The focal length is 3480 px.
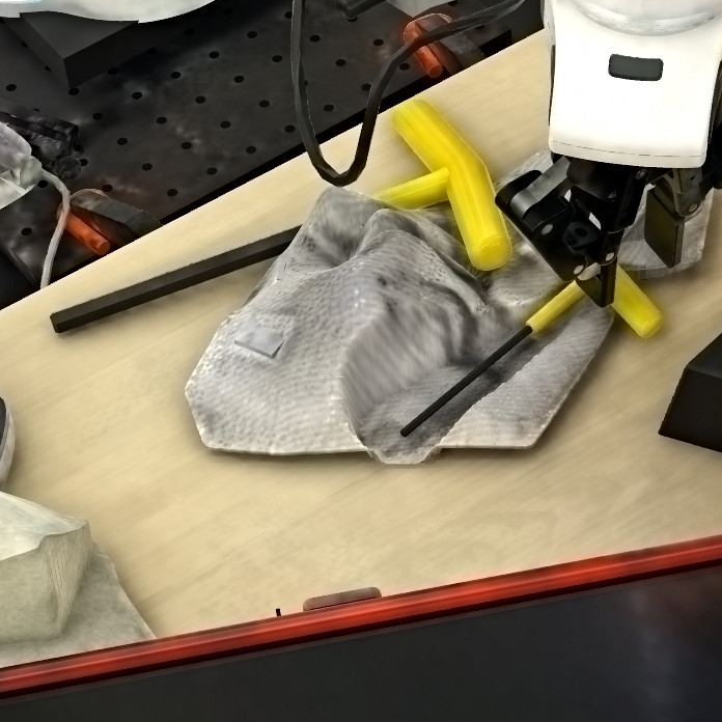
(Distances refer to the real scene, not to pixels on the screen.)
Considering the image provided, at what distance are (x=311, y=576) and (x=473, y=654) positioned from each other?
0.401 metres

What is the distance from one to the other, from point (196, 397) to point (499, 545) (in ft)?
0.520

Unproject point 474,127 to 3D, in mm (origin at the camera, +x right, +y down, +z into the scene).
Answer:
(55, -114, 1698)

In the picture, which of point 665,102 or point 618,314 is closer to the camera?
point 665,102

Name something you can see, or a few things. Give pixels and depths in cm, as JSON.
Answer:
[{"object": "large yellow hex key", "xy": [434, 134], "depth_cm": 166.4}]

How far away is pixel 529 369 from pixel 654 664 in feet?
1.519

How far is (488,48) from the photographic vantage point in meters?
1.899

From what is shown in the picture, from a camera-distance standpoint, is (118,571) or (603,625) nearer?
(603,625)

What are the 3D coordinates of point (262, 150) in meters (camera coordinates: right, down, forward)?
(-0.052, -0.112, 1.855)

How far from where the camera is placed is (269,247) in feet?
5.357

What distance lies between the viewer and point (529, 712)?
1.106m

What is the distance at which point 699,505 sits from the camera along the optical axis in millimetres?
1526

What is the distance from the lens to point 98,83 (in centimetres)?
190.2

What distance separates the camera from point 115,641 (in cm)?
148.1

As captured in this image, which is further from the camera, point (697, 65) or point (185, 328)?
point (185, 328)

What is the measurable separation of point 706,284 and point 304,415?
0.204m

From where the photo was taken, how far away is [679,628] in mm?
1122

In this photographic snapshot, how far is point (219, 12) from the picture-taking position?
1.931 meters
